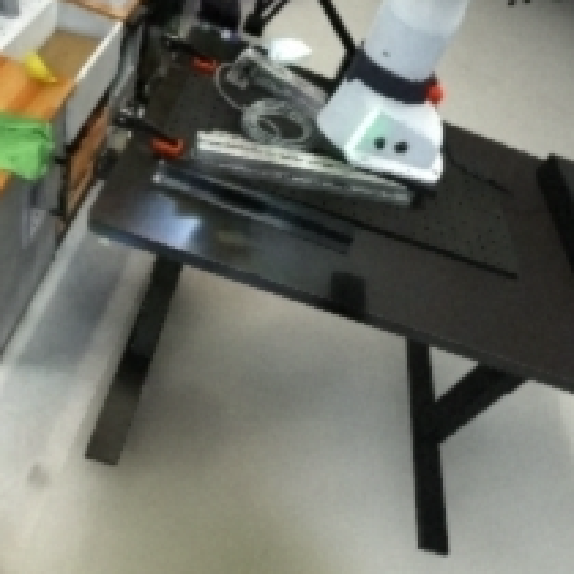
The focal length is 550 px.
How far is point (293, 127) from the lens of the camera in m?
0.946

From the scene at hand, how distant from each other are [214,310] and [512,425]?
955 mm

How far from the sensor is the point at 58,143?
1147mm

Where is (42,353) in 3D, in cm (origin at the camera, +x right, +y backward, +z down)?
(-59.5, -131.2, 15.4)

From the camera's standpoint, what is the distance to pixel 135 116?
761 mm

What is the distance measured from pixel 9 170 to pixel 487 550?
1.379 meters

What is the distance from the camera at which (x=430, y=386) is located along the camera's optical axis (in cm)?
164.9

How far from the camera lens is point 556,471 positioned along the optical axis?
5.461 ft

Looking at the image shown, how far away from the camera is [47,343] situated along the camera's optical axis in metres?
1.333

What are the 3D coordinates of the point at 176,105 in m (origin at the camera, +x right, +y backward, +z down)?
(-0.183, -0.867, -0.299)

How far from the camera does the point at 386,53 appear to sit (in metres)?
0.757

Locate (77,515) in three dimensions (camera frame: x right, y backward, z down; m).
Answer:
(-0.433, -1.137, 0.459)

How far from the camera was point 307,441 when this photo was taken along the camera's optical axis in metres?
1.430

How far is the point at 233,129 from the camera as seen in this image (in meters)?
0.879
